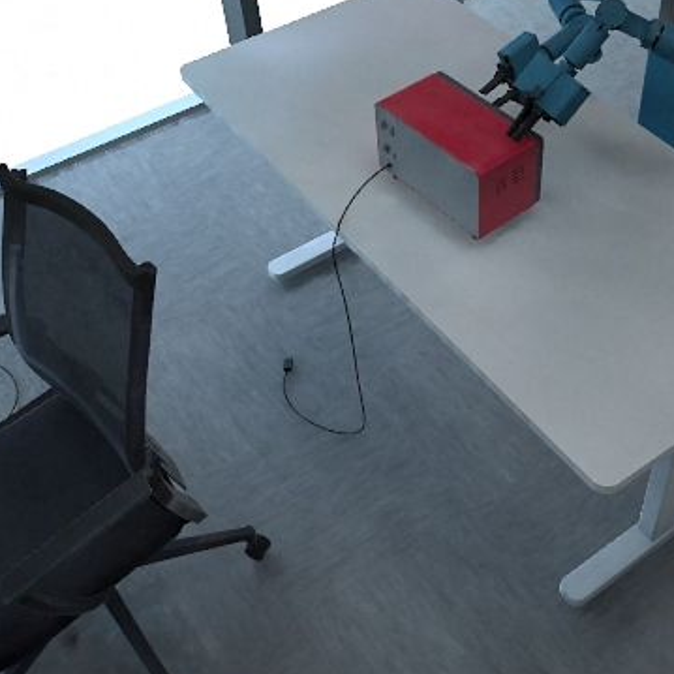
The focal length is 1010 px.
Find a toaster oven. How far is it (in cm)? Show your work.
Location: (428, 145)
Edges: (387, 96), (531, 206)
Apparent size = √((531 - 387)² + (206 - 96)²) = 181 px
Actual size ≈ 38.8 cm
Depth = focal length · actual size / apparent size = 1010 · 38.8 / 181 = 216.5 cm
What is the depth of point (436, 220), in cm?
219.5
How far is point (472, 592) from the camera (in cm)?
239.3
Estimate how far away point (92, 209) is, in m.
3.340
